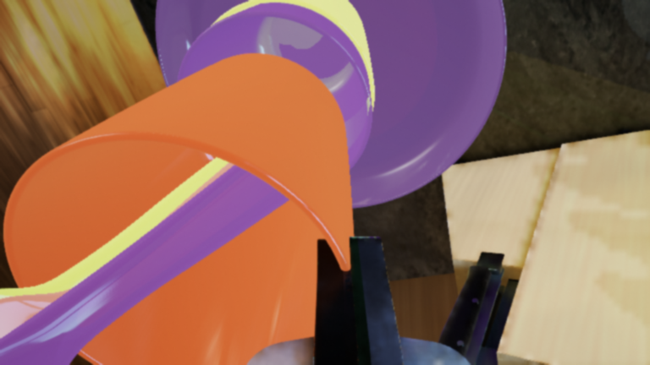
Operator: how far is it the knife at (479, 290) to the purple utensil at (159, 262)
Use inches.
Robot: Approx. 7.5 in.
Operator: Which sits further from the lens, the purple utensil at (159, 262) or pixel (509, 187)?
Robot: Pixel (509, 187).
Operator: Could you work out the distance between pixel (570, 146) and pixel (509, 187) (inches)?
Robot: Approx. 2.4 in.
Operator: Please report the distance between the lens and pixel (570, 146). Use inches.
Robot: Approx. 13.7 in.
Operator: What is the depth value of the knife at (479, 290) (inches)?
Robot: Approx. 10.1 in.
Operator: Where along the depth axis is pixel (346, 331), counting from the camera (inches)?
Robot: Approx. 3.2 in.
